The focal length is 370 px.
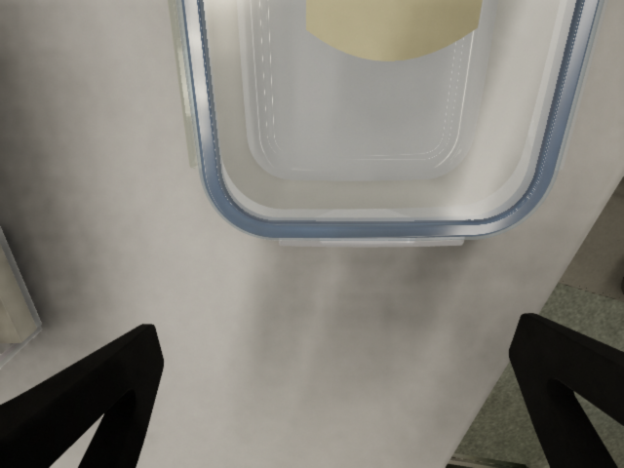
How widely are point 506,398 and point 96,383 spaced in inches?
47.99

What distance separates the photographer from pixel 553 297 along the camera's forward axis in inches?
35.79

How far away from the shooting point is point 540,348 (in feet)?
0.266

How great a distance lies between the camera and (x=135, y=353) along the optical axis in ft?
0.262

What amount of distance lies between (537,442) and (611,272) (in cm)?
79.3

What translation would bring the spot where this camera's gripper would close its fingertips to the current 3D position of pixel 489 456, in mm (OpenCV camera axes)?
(542, 660, 1044)

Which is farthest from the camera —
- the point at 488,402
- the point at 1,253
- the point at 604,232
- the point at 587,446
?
the point at 488,402

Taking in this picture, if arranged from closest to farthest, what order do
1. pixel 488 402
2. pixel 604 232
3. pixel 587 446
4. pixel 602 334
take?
1. pixel 587 446
2. pixel 604 232
3. pixel 602 334
4. pixel 488 402

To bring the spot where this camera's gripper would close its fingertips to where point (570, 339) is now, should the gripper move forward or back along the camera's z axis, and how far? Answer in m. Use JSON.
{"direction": "back", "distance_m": 0.021}

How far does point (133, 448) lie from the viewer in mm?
79

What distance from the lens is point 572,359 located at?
71 millimetres

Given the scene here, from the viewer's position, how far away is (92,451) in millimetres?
74

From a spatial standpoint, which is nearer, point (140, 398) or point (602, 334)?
point (140, 398)

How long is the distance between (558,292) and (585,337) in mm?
1002

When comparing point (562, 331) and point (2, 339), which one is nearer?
point (562, 331)

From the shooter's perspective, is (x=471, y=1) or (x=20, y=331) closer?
(x=471, y=1)

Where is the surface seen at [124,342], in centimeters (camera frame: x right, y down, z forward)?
(-3.9, 2.3, 7.7)

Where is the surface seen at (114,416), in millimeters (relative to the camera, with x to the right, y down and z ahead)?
(-42, 39, 79)

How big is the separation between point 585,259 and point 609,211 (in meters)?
0.083

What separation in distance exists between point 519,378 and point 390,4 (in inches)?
3.55

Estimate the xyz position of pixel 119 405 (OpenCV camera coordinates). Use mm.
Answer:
(-42, 37, 80)

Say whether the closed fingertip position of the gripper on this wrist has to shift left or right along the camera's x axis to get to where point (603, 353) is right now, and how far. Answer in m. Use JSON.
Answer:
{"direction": "right", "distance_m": 0.046}

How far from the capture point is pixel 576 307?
0.919 meters

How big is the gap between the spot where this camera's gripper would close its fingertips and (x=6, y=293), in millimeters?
142

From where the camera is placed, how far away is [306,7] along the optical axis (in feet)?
0.252

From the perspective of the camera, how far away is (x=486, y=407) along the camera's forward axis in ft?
3.461

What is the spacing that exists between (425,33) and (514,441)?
135.8 cm
